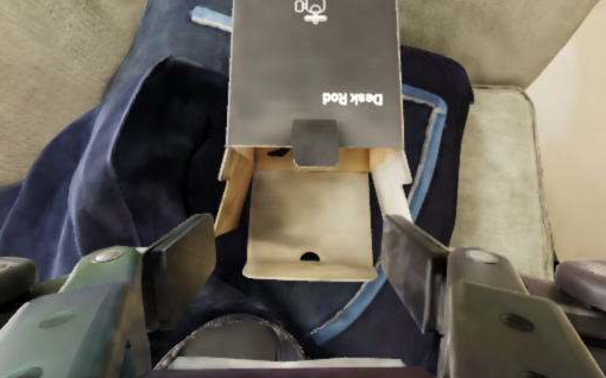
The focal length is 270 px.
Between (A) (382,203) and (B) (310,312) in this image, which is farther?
(B) (310,312)

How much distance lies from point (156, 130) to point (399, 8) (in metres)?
0.33

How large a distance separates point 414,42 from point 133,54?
13.71 inches

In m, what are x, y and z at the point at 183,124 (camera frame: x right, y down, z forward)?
(-0.084, -0.046, 0.186)

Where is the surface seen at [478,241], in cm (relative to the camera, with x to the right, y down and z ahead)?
(22.8, 6.8, 35.6)

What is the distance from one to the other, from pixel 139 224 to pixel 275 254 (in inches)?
3.41

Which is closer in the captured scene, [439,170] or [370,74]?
[370,74]

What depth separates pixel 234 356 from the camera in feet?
0.64

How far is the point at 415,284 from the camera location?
7.5 cm

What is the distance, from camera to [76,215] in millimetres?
128

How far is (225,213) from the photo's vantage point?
0.15 meters

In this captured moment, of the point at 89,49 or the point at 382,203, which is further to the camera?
the point at 89,49

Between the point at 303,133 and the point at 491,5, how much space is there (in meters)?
0.36

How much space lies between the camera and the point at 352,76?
0.13 meters

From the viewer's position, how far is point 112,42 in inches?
10.95

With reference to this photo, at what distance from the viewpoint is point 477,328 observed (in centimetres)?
2.9

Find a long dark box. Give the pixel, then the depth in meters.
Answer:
(326, 26), 0.136 meters

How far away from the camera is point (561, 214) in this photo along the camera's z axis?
0.83 m
